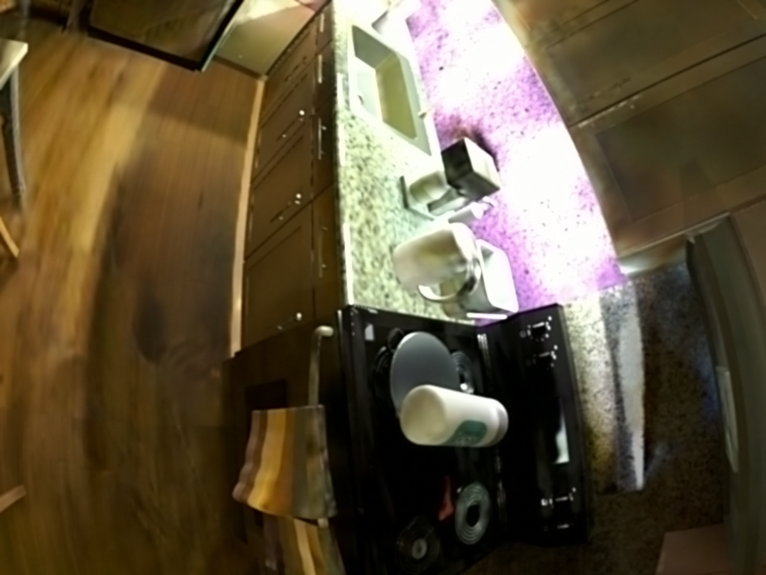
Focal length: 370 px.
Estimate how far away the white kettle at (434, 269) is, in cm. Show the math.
Real size ≈ 24.2 cm
Endpoints: (400, 281), (479, 255)
Size in pixels = sqrt((479 - 400)^2 + (281 - 255)^2) = 83 px
Distance from the camera = focal length * real size / size in pixels = 370 * 24.2 / 83 = 107.9 cm
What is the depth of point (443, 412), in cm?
67.4
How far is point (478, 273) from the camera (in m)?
0.990
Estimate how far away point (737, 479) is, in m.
0.450
